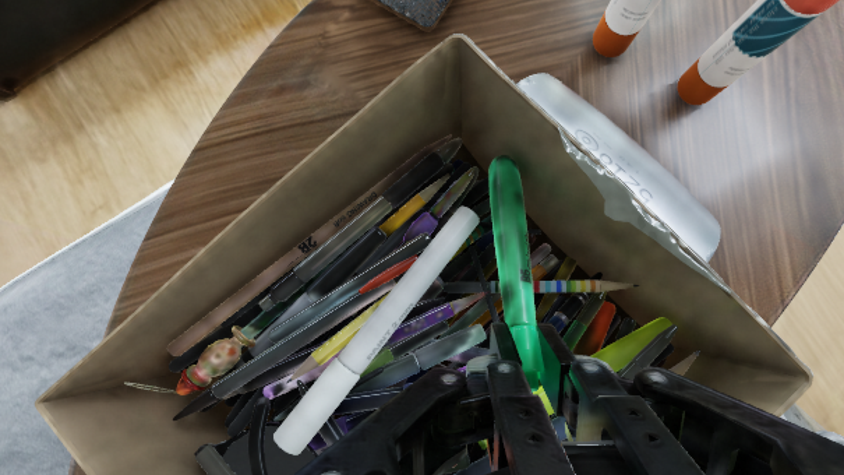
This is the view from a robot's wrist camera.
Is the clear pen at (335, 242) higher or lower than the gripper's aim point in the wrist camera, and by what distance? I need it in cm. Just the number. Count up as positive.
Answer:
3.8
How much should the claw move across and up or down to aim at the lime highlighter at (614, 352)? I need it in cm. Just the number. Positive means right and up.
Answer:
5.6, -1.8
What's the camera depth reading for the clear pen at (335, 242)? I need it in cm. Just the number.
Answer:
20.2
Operator check: the clear pen at (335, 242) left or right of TCP?
Answer:
left
In the direction the gripper is pointing, how far off is the lime highlighter at (614, 352)? I need it in cm. Just the number.
Answer:
2.7
